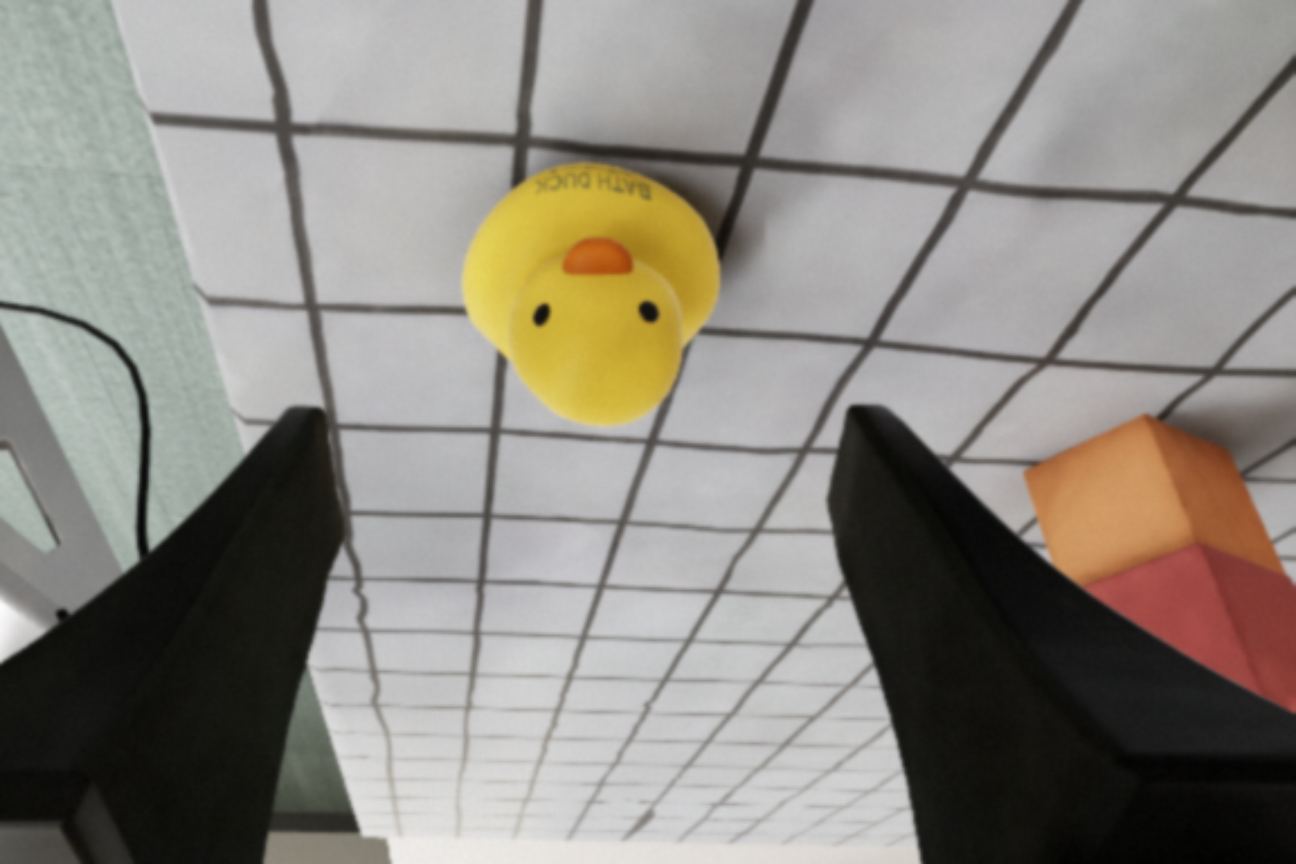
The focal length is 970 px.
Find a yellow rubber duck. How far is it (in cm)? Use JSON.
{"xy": [626, 311], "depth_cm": 14.4}
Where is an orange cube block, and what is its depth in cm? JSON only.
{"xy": [1184, 493], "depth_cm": 21.8}
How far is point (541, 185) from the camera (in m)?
0.161
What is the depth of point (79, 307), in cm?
145.0
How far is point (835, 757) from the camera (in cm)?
49.8
